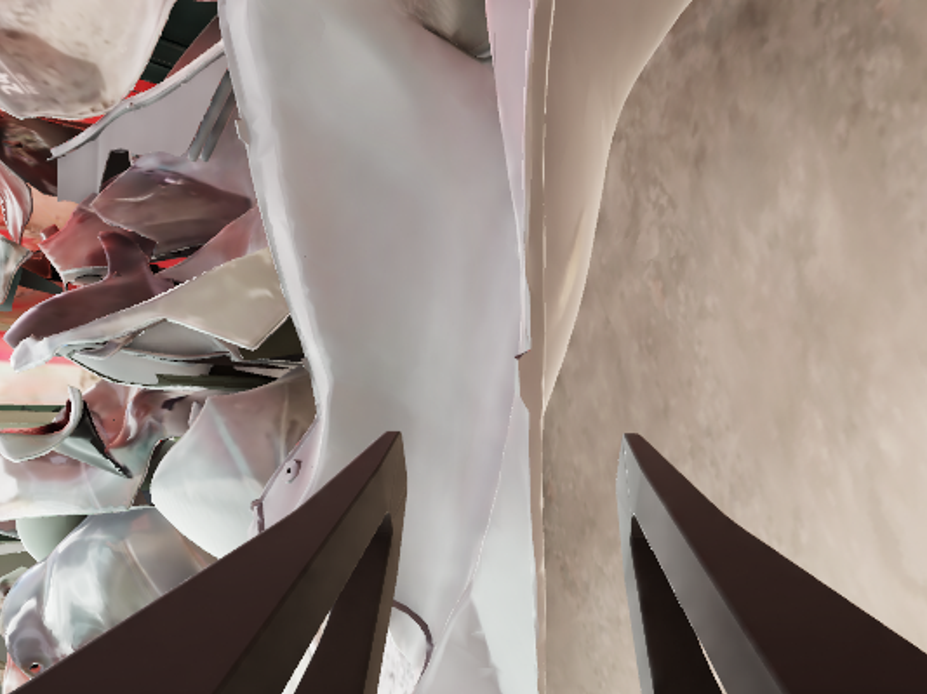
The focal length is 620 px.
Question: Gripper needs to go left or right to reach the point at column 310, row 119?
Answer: left

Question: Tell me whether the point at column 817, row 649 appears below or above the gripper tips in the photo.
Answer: below

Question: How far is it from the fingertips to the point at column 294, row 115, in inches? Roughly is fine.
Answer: about 12in

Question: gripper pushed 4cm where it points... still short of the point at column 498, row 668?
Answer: yes

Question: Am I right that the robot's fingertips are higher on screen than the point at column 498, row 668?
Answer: yes

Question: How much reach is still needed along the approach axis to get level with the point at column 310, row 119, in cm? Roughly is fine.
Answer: about 28cm

